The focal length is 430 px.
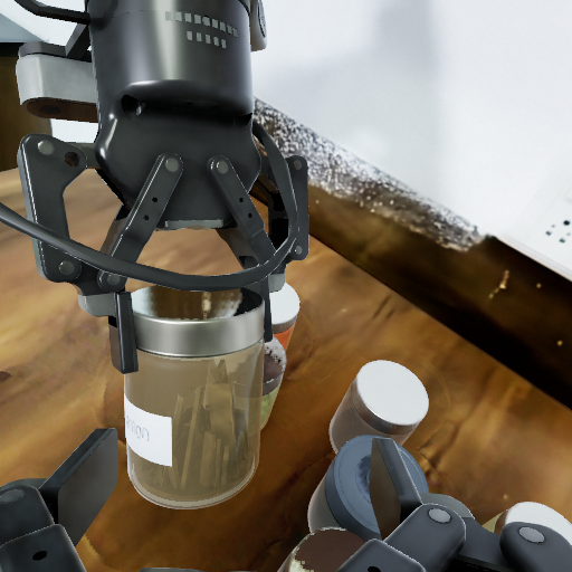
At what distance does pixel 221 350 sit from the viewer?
0.194 meters

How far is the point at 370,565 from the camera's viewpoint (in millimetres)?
80

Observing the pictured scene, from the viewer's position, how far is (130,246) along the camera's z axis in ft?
0.618

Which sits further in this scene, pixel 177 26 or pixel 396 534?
pixel 177 26

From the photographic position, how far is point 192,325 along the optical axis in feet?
0.613

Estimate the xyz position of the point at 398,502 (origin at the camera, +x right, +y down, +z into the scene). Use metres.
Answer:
(0.029, 0.056, 0.110)

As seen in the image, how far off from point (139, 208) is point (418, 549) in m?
0.160

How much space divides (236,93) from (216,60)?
15mm

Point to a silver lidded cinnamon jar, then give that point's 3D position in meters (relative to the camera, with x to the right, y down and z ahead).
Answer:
(207, 399), at (-0.036, 0.052, 0.196)

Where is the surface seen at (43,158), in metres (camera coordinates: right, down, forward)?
(-0.096, -0.050, 0.168)

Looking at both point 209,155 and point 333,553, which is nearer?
point 209,155

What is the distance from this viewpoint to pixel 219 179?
0.680 ft

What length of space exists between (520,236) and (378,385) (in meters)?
0.302

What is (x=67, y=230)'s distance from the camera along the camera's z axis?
175mm

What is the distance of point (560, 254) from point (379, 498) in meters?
0.513

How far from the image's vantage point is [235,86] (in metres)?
0.190

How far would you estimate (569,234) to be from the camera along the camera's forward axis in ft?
1.684

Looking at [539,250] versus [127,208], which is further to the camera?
[539,250]
